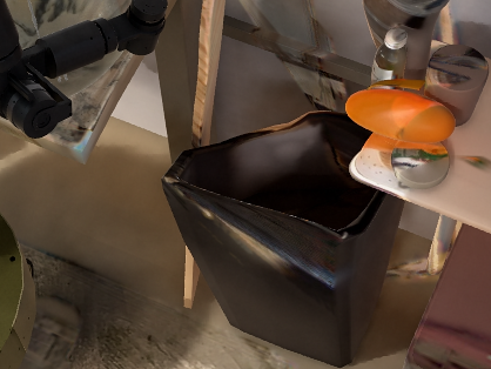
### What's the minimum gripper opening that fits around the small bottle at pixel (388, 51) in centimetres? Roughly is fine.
Roughly 5 centimetres.

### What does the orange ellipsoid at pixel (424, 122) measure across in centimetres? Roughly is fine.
Roughly 9 centimetres.

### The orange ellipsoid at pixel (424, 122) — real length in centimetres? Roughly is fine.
Roughly 20 centimetres.

